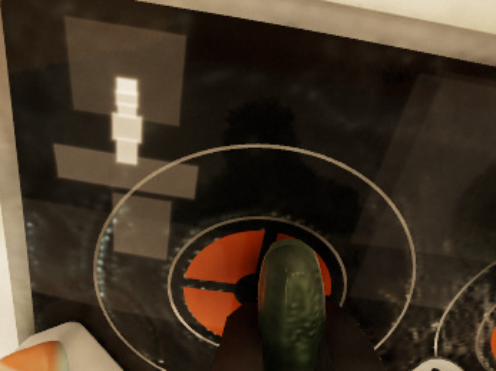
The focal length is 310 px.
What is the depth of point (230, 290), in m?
0.105
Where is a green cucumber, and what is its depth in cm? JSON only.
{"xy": [300, 324], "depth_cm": 7.8}
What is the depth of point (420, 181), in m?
0.091
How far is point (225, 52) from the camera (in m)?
0.078
